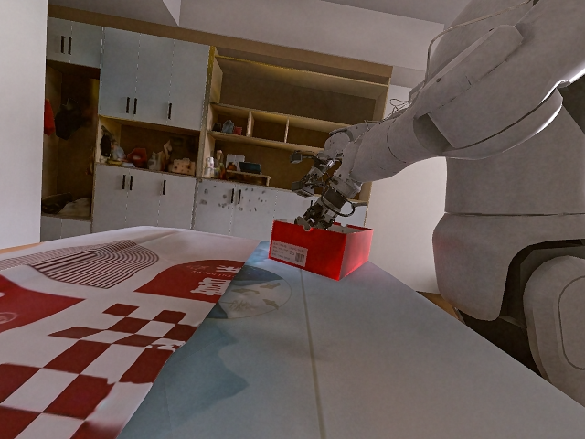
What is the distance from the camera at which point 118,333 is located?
0.812ft

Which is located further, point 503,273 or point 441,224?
point 441,224

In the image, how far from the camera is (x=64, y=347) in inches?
8.19

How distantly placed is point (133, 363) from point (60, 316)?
0.140 meters

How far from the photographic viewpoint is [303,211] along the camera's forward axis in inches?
92.28

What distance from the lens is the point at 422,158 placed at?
0.355 metres

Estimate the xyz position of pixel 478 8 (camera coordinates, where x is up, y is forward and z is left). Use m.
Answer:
(0.350, 0.382, -0.309)

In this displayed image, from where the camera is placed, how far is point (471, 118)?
0.249m

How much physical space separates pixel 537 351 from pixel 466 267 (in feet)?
0.535

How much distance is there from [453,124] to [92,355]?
0.433 m

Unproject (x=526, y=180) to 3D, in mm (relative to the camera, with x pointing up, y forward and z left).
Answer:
(64, 376, -383)

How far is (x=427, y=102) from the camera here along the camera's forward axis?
272 mm

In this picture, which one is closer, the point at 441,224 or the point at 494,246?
the point at 494,246

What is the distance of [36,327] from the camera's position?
236mm

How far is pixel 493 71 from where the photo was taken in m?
0.224

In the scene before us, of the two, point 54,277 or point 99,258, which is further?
point 99,258

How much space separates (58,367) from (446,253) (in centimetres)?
59.2

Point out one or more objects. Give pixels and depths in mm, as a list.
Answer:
- red shoebox (292,240): 584 mm
